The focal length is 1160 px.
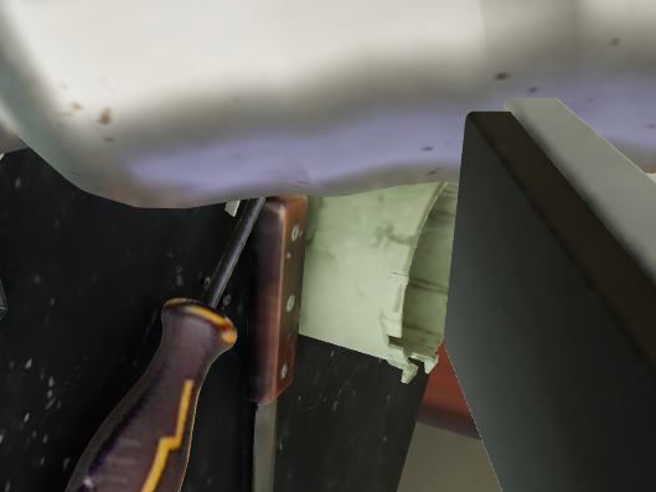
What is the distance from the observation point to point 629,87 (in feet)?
0.484

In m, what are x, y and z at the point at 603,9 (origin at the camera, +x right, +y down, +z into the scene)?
(0.031, -0.027, 0.135)

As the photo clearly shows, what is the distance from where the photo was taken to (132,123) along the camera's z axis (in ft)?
0.496

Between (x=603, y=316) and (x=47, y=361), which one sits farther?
(x=47, y=361)

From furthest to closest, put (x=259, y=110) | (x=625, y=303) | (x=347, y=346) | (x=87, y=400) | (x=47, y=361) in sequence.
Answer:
(x=347, y=346) > (x=87, y=400) > (x=47, y=361) > (x=259, y=110) > (x=625, y=303)

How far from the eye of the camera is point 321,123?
15.2cm

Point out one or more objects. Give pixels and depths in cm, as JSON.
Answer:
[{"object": "brown handled knife", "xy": [273, 300], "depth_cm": 51.7}]

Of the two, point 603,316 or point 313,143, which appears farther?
point 313,143

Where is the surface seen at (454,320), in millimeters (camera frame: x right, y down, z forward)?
(9, 6, 87)

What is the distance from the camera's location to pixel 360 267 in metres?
0.529

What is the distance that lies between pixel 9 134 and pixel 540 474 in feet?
0.443

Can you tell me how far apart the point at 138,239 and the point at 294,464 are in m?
0.238

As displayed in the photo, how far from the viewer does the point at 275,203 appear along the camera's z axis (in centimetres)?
50.3

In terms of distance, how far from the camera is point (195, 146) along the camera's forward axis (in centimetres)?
15.8

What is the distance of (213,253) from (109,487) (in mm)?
125

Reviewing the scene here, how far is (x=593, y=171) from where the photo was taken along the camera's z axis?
0.070 m

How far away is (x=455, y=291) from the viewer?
87mm
